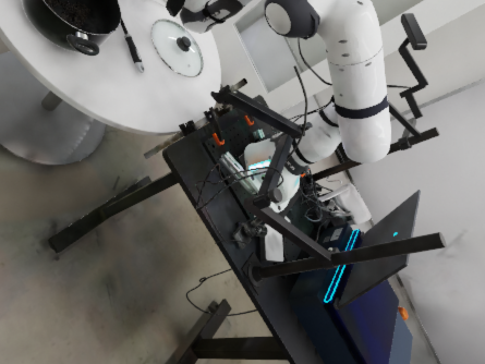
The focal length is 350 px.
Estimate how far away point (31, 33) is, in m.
0.899
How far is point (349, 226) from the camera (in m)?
1.204
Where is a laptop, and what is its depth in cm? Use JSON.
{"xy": [370, 305], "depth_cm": 104.3}
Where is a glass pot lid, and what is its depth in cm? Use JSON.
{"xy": [173, 48], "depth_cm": 125.5}
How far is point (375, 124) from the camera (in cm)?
75.3
